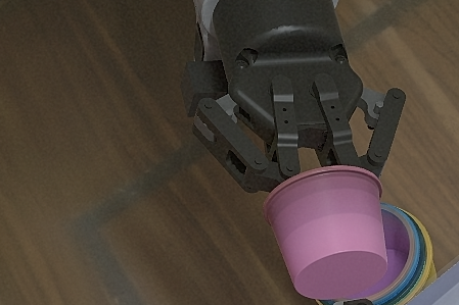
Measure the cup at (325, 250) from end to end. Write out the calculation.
Physical size ≈ 8.1 cm
Edge pixels: (320, 167), (329, 299)
Apparent size = √((329 - 320)² + (299 - 167)²) = 132 px
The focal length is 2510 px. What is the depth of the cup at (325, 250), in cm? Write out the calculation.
Distance from the camera = focal length × physical size / apparent size = 2510 × 8.1 / 132 = 154.0 cm
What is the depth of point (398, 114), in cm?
151.1
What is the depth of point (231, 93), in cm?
149.8
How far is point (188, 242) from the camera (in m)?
1.79
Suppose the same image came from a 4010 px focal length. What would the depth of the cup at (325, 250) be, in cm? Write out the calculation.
Distance from the camera = focal length × physical size / apparent size = 4010 × 8.1 / 132 = 246.1 cm
